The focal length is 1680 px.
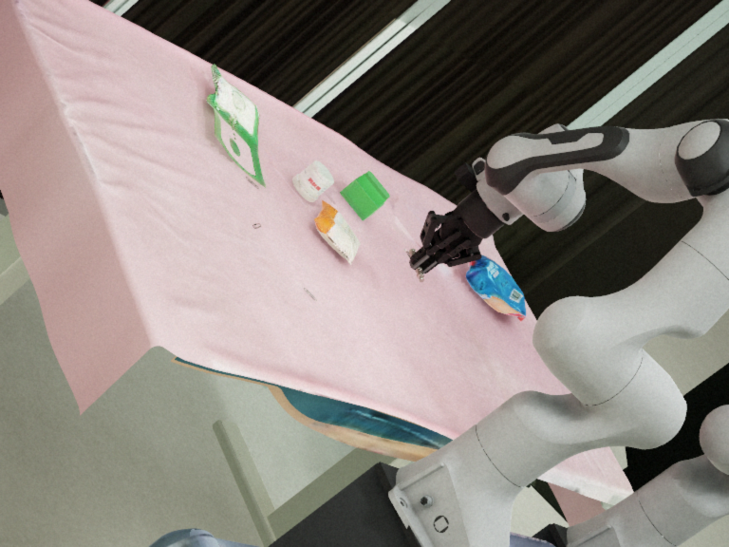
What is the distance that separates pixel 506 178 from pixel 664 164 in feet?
0.856

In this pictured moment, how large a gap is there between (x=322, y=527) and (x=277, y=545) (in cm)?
8.1

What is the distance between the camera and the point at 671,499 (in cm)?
265.7

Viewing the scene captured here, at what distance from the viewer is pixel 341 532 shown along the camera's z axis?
2.367 meters

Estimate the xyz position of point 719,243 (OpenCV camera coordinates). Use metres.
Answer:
(0.468, -0.040, 2.224)

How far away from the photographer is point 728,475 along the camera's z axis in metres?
2.681

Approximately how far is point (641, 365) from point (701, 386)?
180.6cm

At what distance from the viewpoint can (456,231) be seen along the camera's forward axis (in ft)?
9.082

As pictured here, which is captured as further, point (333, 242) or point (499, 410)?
point (333, 242)

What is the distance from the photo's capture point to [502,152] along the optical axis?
259.1 cm

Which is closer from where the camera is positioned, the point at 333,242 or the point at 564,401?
the point at 564,401

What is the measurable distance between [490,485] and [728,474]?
19.78 inches

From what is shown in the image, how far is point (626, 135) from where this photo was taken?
248.0cm

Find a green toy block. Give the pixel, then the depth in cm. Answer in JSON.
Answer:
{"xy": [369, 191], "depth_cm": 296.8}

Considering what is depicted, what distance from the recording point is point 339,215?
9.258 ft

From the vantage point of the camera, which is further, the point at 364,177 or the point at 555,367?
the point at 364,177

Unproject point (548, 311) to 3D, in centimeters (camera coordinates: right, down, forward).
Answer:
(24.3, 5.1, 223.1)

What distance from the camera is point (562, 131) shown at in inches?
100.67
